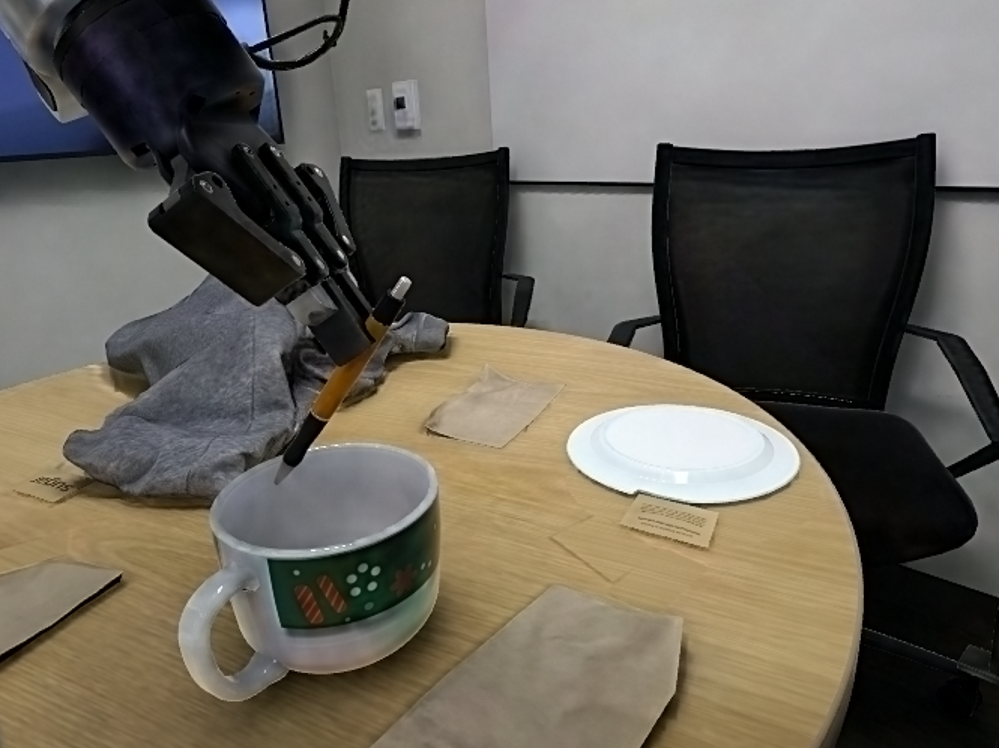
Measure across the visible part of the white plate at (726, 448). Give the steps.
Physical size ≈ 18.6 cm
Opposite edges: (569, 435), (797, 470)
Size in the image = sqrt((797 - 569)^2 + (470 - 435)^2) = 231 px
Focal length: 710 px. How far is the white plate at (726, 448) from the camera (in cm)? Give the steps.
Distance = focal length * physical size / size in the image = 710 * 18.6 / 231 = 57.2 cm
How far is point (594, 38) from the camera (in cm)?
158.2
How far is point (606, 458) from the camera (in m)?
0.572
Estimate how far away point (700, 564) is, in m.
0.449
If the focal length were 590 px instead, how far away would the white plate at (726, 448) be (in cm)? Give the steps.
Distance = focal length * physical size / size in the image = 590 * 18.6 / 231 = 47.5 cm
